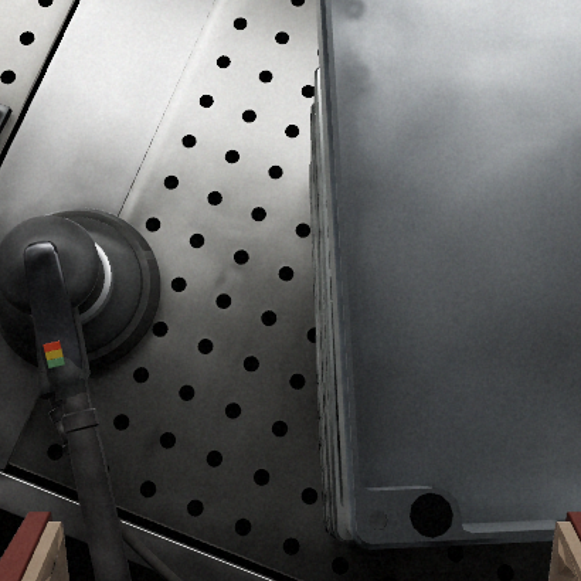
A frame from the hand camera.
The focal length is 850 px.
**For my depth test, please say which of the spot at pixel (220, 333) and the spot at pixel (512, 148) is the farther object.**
spot at pixel (220, 333)

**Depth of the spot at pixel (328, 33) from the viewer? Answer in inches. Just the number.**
10.9

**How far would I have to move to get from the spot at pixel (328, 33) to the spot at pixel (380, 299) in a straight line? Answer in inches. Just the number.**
3.7

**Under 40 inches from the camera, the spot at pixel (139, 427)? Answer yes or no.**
yes

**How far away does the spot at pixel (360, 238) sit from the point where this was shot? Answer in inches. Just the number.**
11.9

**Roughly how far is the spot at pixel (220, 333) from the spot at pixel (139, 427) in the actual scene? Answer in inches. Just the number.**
3.4

